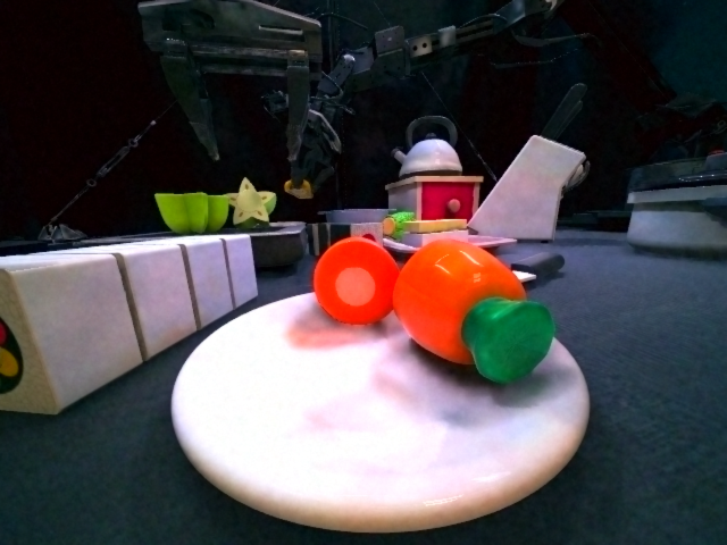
Please give distance of the white knife holder at 528,187 from the toy paring knife at 523,269. Give it in meters. Just the number.
0.230
Depth check: is the pot at 679,223 in front of the toy paring knife at 523,269 from the camera's point of view? Write 1 for yes and 0 for no.
0
Now find how far point 601,82 is from the pot at 679,223. Give it in meters. Just the number.
0.666
What is the depth value of the white knife holder at 528,187 in meters? Just the number.
0.322
Tell me how far into the scene point 98,472 sits, measured from the camera. Give it in meters. Just the number.
0.047
Which of these is closer to the viewer: point 174,315 or point 289,234?
point 174,315
